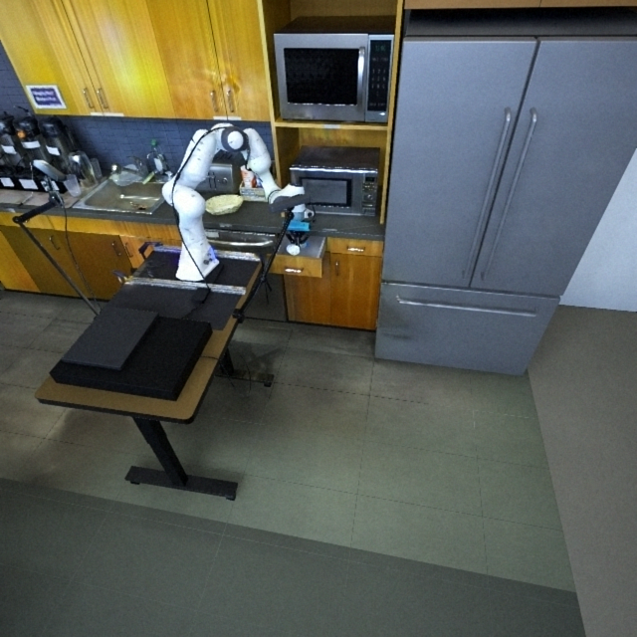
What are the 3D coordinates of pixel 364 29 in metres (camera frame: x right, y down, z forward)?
(0.199, -1.241, 1.759)

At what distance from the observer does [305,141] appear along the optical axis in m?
2.539

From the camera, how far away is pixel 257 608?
172.5 cm

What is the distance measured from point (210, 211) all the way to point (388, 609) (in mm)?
2162

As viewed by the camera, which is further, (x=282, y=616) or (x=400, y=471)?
(x=400, y=471)

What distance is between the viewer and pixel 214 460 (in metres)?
2.218

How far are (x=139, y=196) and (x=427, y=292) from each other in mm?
2091

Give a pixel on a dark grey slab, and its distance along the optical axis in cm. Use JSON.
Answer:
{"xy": [100, 350], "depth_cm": 151.9}

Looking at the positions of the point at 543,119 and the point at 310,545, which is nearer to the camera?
the point at 543,119

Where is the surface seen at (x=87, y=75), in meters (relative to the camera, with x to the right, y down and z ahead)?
(-1.260, -1.325, 2.230)

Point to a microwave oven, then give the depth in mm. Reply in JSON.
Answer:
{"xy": [311, 73], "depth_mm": 1843}

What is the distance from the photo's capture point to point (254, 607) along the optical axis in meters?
1.728

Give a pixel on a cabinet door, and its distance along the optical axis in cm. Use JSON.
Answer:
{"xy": [192, 72], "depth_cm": 211.2}

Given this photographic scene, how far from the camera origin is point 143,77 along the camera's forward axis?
2179 mm

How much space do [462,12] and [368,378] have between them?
6.307 feet

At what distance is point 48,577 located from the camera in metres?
1.835

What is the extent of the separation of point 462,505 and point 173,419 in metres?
1.458

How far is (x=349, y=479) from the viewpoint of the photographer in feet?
6.945

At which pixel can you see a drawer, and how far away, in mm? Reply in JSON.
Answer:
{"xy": [348, 245], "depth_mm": 2323}

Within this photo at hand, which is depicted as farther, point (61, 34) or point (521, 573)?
point (61, 34)

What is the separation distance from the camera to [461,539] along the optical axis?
6.204ft
